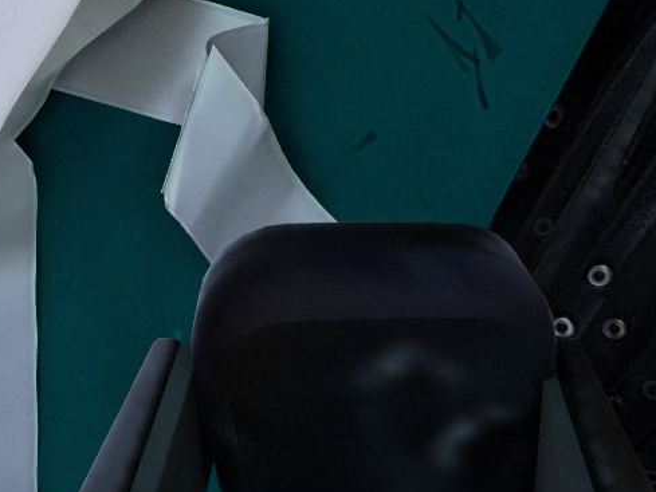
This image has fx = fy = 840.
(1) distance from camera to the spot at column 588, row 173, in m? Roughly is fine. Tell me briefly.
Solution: 0.39 meters from the camera.
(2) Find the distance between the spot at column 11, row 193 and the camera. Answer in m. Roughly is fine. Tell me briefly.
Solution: Depth: 0.31 meters.
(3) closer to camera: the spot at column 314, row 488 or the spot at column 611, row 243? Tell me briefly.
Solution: The spot at column 314, row 488, it seems.
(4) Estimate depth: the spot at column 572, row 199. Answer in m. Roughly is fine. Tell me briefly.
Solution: 0.39 meters from the camera.
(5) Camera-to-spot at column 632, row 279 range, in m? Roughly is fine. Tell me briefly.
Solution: 0.39 meters, roughly.
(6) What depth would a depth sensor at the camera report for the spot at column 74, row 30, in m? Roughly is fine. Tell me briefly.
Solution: 0.29 meters or so.
